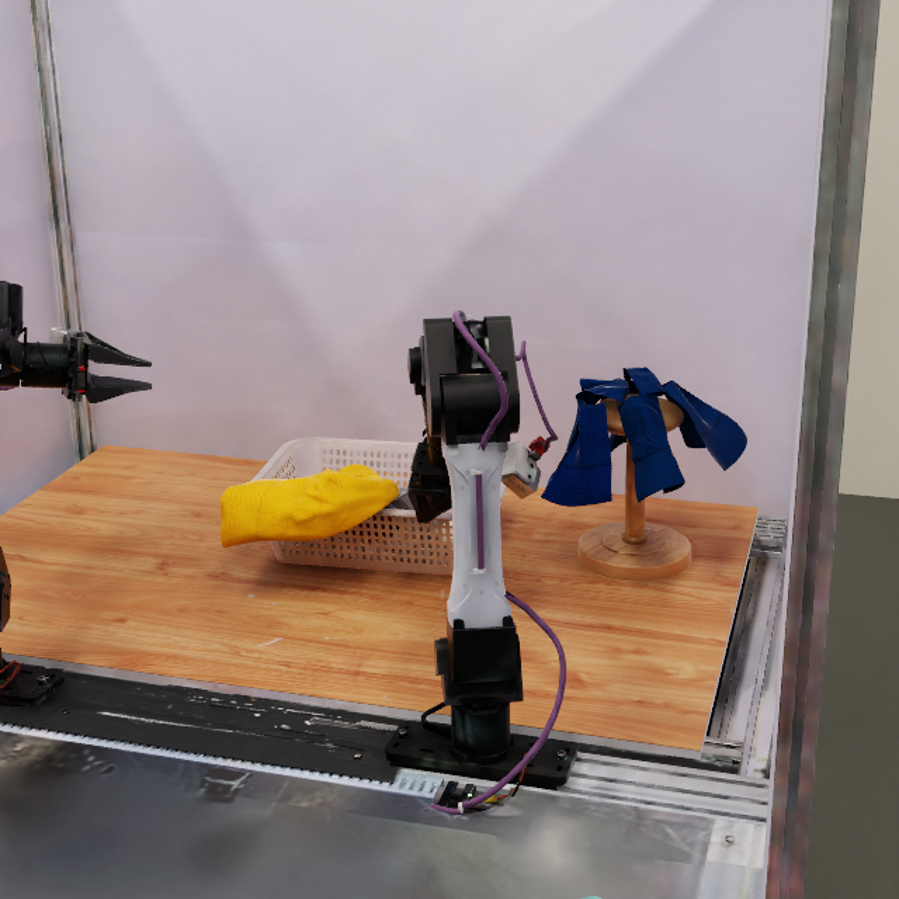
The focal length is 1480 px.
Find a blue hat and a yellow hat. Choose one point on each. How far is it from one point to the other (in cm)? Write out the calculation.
Blue hat: pixel (589, 447), depth ~ 195.8 cm
Yellow hat: pixel (332, 495), depth ~ 191.8 cm
Difference in the image plane ~ 34.3 cm
Depth difference = 195.8 - 191.8 = 4.0 cm
Distance = sqrt(difference in the image plane**2 + depth difference**2) = sqrt(34.3**2 + 4.0**2) = 34.5 cm
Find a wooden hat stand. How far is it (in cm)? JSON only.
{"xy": [621, 541], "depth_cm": 205.7}
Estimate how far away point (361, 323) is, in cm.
231.7
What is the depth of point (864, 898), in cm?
255.6
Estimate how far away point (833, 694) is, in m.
3.208
